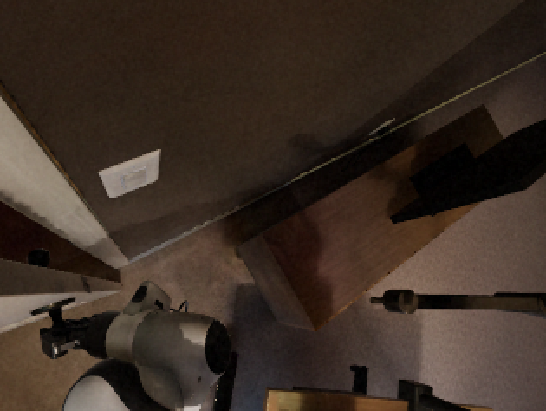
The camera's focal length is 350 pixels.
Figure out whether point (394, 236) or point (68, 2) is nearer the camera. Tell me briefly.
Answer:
Between point (394, 236) and point (68, 2), the nearer to the camera turns out to be point (68, 2).
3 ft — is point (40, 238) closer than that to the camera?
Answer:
No
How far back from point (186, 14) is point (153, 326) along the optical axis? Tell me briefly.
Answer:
The front-to-back separation from point (186, 14) back to point (153, 326) is 0.9 ft.
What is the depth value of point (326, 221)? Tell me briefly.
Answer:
The range from the camera to point (326, 221) is 4.4 ft.
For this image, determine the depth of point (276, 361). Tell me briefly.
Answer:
Point (276, 361) lies at roughly 5.3 ft from the camera.
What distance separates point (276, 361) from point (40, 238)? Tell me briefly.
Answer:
Point (276, 361) and point (40, 238) are 3.7 ft apart.
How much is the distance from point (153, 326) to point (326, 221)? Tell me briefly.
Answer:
A straight line from point (153, 326) to point (326, 221) would be 3.1 ft long.
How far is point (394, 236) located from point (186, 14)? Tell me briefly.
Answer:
The Euclidean distance from point (394, 236) to point (186, 14) measures 4.4 ft.
